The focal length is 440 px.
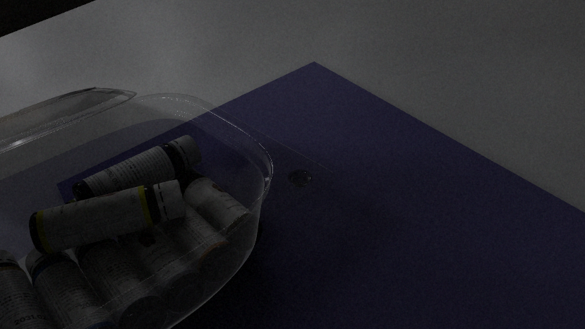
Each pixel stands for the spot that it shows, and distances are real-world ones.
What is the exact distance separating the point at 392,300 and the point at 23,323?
18.3 centimetres

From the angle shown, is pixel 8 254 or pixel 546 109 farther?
pixel 546 109

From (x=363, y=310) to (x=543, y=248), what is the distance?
0.110 metres

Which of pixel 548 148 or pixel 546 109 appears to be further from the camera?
pixel 546 109

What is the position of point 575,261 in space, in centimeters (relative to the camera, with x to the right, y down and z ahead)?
(15.5, 5.3, 24.6)

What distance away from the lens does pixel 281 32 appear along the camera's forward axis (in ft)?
1.673

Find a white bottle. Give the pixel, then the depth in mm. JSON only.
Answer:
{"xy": [85, 226], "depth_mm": 227}

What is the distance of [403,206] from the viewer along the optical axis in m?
0.289

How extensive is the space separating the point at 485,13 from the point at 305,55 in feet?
0.666

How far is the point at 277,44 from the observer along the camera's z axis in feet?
1.607

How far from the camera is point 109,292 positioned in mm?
215

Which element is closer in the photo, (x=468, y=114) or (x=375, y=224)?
(x=375, y=224)

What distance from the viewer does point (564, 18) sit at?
1.510 feet

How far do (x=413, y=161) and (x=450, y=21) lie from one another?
23.7cm

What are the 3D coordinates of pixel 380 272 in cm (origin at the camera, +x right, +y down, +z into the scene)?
(5.0, 6.2, 25.3)

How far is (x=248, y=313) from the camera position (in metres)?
0.241

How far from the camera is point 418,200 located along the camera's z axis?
0.956ft

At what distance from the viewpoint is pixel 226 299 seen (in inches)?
9.83
